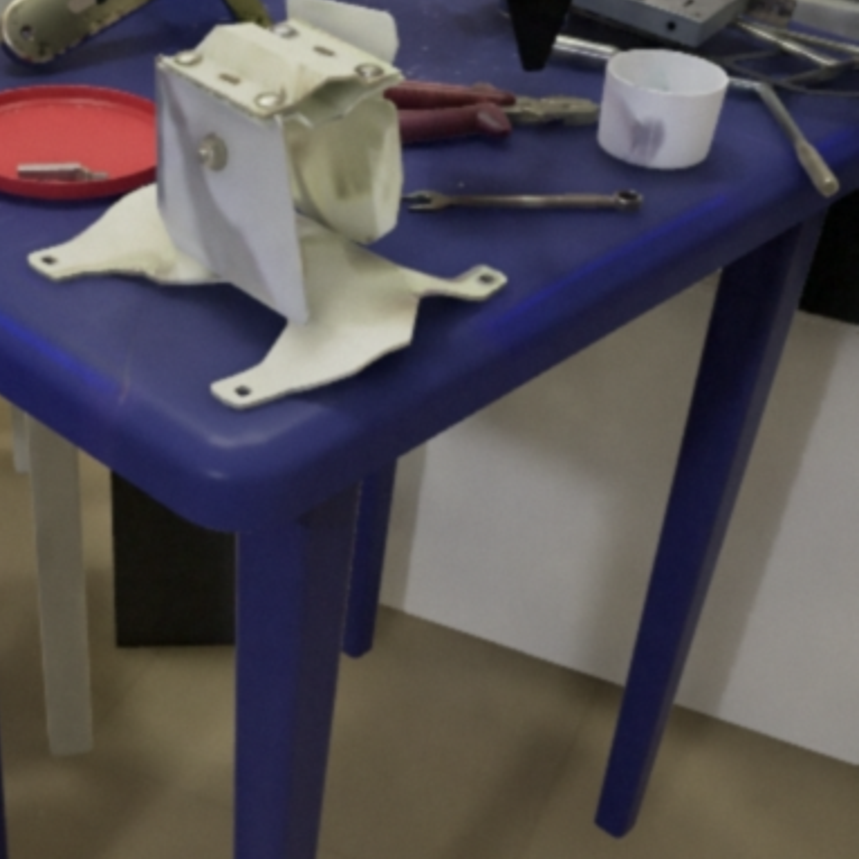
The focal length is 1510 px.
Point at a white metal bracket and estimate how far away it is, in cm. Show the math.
Position in the image: (218, 200)
Opposite edges: (173, 56), (317, 385)
Size in pixels = √((317 - 173)² + (385 - 56)²) = 359 px
Actual size ≈ 15.9 cm
Distance = focal length · actual size / size in pixels = 1510 · 15.9 / 359 = 66.9 cm
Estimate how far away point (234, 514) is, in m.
0.632
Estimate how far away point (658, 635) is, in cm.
124.5
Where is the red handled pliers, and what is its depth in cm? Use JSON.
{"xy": [447, 108], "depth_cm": 87.2}
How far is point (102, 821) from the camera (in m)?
1.382
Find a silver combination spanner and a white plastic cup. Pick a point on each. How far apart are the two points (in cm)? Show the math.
Silver combination spanner: at (629, 202), depth ≈ 80.6 cm
White plastic cup: at (667, 99), depth ≈ 82.6 cm
Gap in the image plane ≈ 6.6 cm
Depth gap = 82.6 - 80.6 = 2.0 cm
Straight-line distance = √(gap in the image plane² + depth gap²) = √(6.6² + 2.0²) = 6.9 cm
